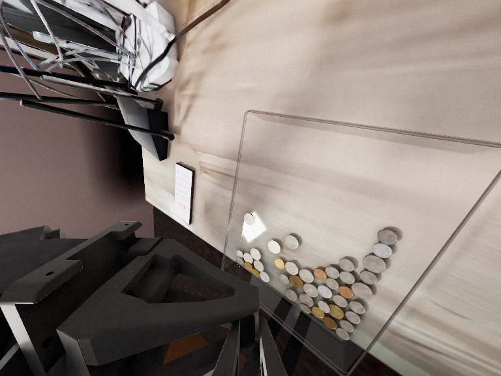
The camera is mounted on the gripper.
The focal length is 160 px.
[request] Check whether the coin at (393,237) sits less than 13 cm away from the jaw tips.
[reply] No
[request] For alignment with the black wifi router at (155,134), what lateral step should the arm take, in cm?
[reply] left: 21.0
[request] What's the horizontal offset of the dark brown strip at (192,25) from the tool tip in this view, in cm?
[reply] left: 10.5
[request] For the dark brown strip at (192,25), give the up-or-down offset from the gripper's boresight in the wrist image. Answer in cm.
[reply] up: 31.6
[request] Along the line the hand is pointing, how far ahead of the fingertips does the dark brown strip at (192,25) lie, in cm?
[reply] 28.1
